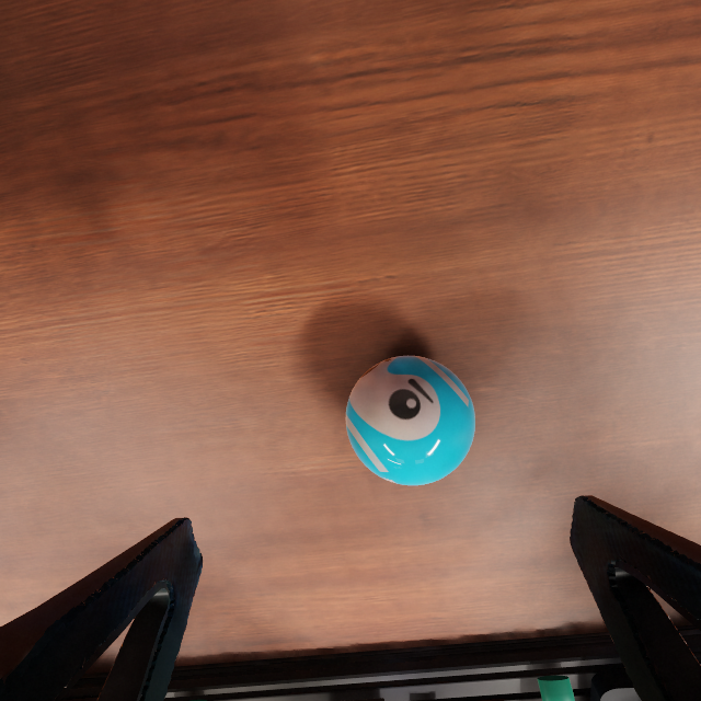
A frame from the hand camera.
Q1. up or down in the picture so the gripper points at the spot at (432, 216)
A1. Pointing the TCP at the spot at (432, 216) means moving it in the image up.

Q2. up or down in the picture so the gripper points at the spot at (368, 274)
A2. Pointing the TCP at the spot at (368, 274) means moving it in the image up.

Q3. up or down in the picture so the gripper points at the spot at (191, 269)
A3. Pointing the TCP at the spot at (191, 269) means moving it in the image up.

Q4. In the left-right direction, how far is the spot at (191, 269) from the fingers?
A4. Taken left-right from the claw, the spot at (191, 269) is located 8.9 cm left.

